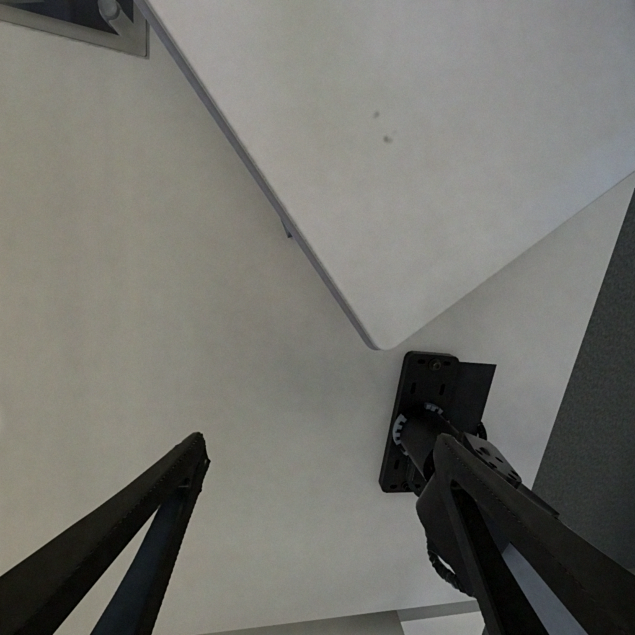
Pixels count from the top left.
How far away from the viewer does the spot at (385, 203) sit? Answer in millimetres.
126 mm, roughly.
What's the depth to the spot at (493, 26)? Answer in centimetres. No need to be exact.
Looks like 12 cm.
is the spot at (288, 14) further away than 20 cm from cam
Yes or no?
No.
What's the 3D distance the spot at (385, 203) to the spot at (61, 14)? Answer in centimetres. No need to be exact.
The distance is about 43 cm.
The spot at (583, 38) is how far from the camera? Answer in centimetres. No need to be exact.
Estimated at 12 cm.
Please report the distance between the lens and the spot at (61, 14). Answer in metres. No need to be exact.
0.25 m.
